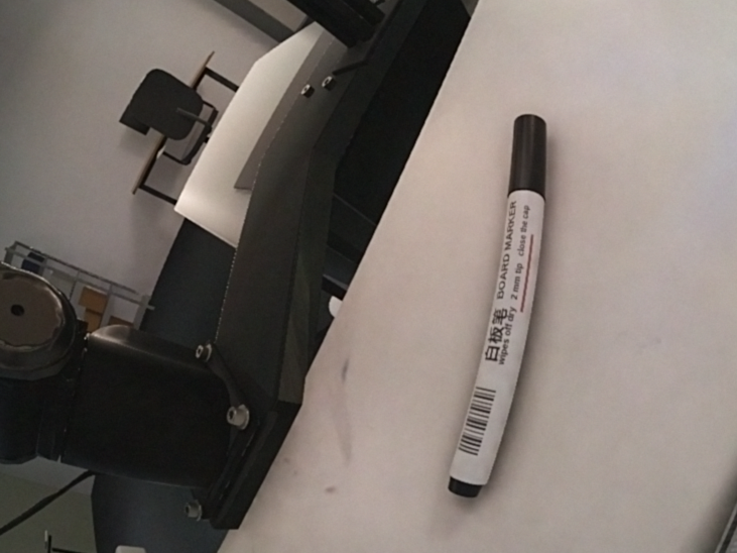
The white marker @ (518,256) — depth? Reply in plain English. In camera coordinates, the white marker @ (518,256) has a depth of 0.114m.
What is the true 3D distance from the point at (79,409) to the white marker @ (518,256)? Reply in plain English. Measured point to point, the point at (79,409) and the white marker @ (518,256) are 0.183m apart.
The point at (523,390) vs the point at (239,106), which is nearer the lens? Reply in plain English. From the camera's viewpoint, the closer of the point at (523,390) and the point at (239,106) is the point at (523,390).
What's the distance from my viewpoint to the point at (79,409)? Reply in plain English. Along the camera's viewing axis, the point at (79,409) is 0.117m out.
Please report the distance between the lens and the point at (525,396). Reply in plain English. The distance from the camera to the point at (525,396) comes out to 0.108m.
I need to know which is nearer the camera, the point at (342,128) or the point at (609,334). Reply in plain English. Between the point at (342,128) and the point at (609,334), the one closer to the camera is the point at (609,334).
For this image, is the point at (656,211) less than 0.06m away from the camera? no
